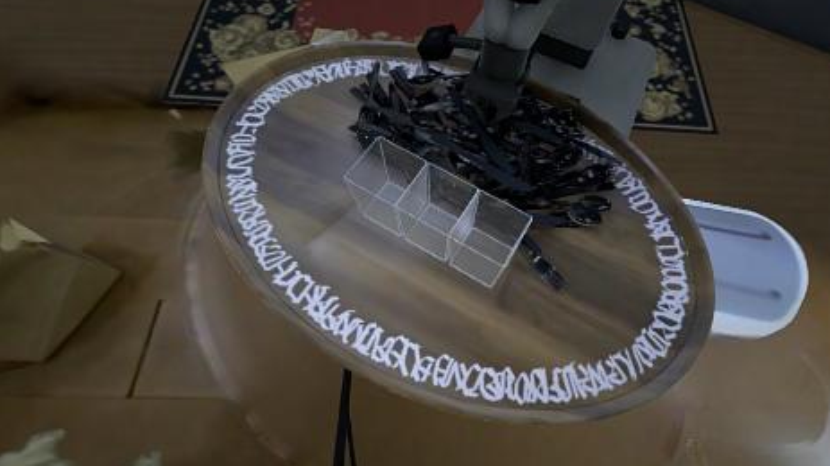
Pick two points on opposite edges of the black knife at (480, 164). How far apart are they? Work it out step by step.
Actual span: about 16.6 cm
Opposite edges: (430, 136), (528, 191)
Span in the image = sqrt((528 - 430)^2 + (191 - 136)^2) = 112 px
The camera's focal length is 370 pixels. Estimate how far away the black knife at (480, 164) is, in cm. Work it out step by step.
Depth = focal length * actual span / span in the image = 370 * 16.6 / 112 = 54.8 cm
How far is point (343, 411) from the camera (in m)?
0.622
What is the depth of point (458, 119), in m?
0.557
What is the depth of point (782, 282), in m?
0.593
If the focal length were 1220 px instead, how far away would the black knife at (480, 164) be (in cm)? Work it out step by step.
Depth = focal length * actual span / span in the image = 1220 * 16.6 / 112 = 180.8 cm
